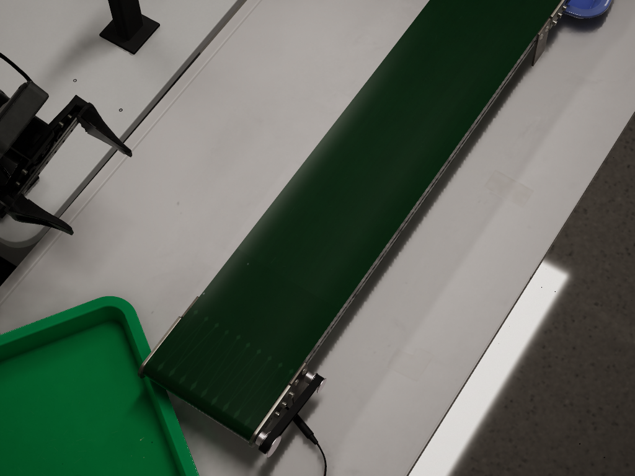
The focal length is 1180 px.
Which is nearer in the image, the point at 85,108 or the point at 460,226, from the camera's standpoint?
the point at 85,108

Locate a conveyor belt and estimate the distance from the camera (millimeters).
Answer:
[339,225], 1374 millimeters

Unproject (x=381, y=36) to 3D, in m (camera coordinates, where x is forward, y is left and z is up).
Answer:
(1.588, -0.086, 0.273)

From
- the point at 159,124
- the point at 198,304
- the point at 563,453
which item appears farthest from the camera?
the point at 159,124

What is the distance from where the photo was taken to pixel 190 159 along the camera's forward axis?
4.913ft

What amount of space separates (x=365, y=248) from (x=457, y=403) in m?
0.219

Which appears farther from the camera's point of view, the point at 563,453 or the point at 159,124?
the point at 159,124

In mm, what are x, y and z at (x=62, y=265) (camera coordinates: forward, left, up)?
(1427, 310, -34)

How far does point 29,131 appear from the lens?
126.8 cm

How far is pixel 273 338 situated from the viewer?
1.307 m

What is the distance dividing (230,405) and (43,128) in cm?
36.1

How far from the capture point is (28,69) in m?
1.570

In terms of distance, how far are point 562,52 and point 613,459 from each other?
59.8 centimetres

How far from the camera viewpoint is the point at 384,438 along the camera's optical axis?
1322mm

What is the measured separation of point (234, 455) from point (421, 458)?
8.83 inches

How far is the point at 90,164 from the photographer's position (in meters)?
1.500

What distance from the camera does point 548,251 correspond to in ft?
4.357

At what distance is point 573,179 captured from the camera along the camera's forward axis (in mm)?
1481
